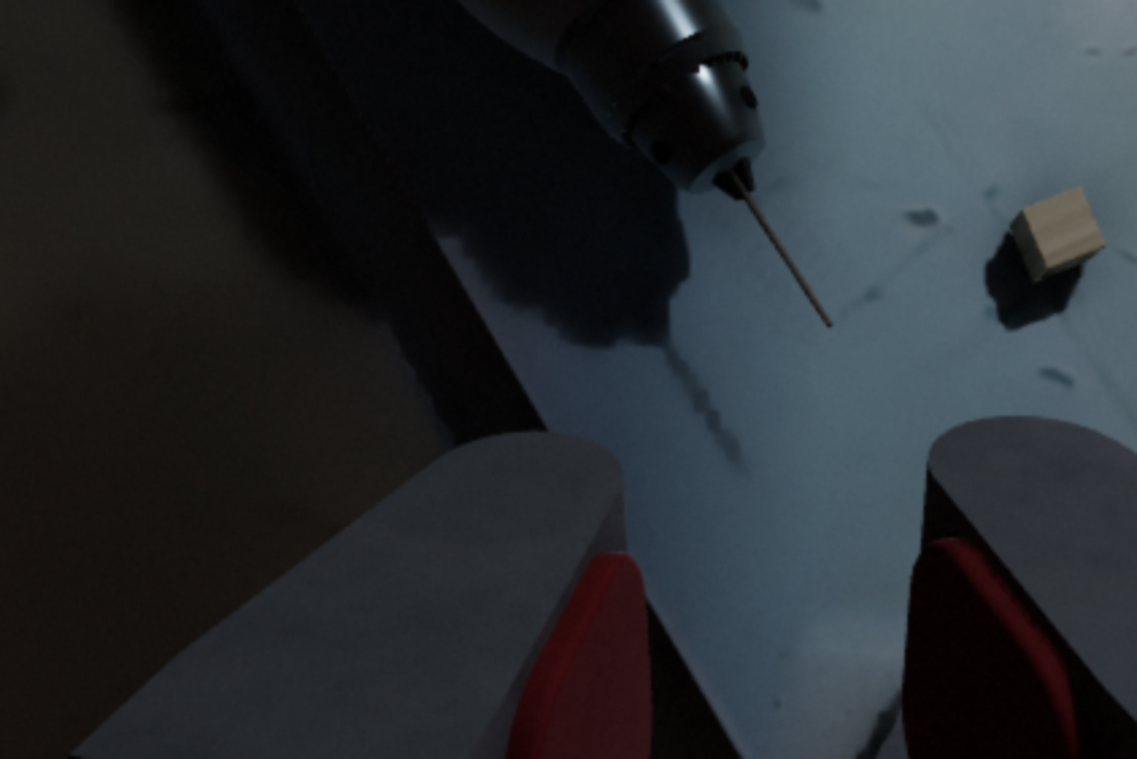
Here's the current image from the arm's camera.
The camera is separated from the loose wooden block located at column 1062, row 225 by eighteen centimetres.
